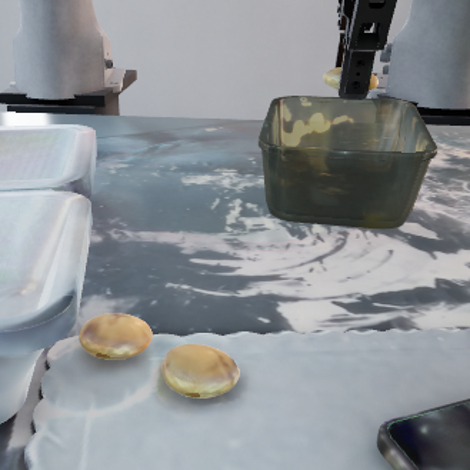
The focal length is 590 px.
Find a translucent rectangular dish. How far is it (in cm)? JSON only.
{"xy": [306, 145], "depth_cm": 61.0}
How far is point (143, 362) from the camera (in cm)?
32.6
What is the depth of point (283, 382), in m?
0.308
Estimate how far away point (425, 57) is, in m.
0.773
